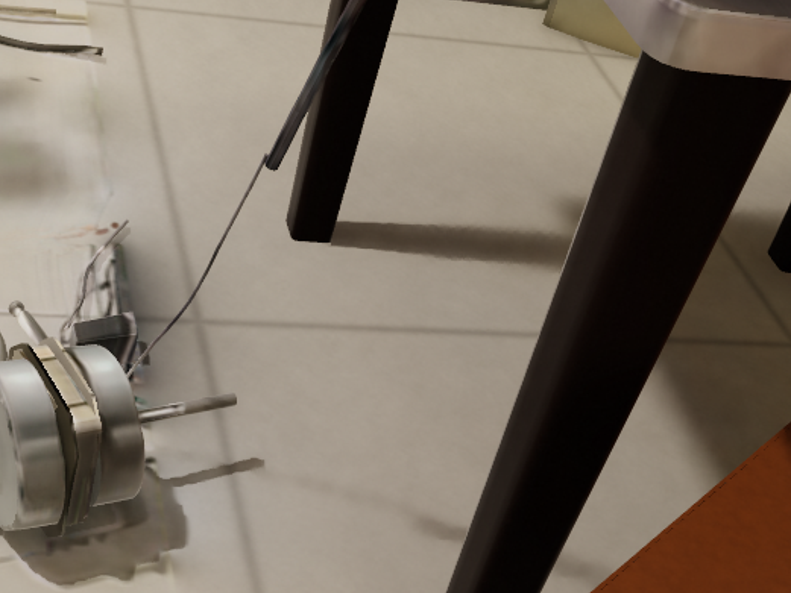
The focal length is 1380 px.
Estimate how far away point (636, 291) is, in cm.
54.8
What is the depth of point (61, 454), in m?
0.711
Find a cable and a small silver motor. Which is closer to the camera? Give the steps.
Cable: pixel (359, 3), depth ~ 62.9 cm
Small silver motor: pixel (53, 423), depth ~ 71.1 cm
Compare the depths: 62.9 < 71.1
Closer: cable
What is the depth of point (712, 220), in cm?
53.0
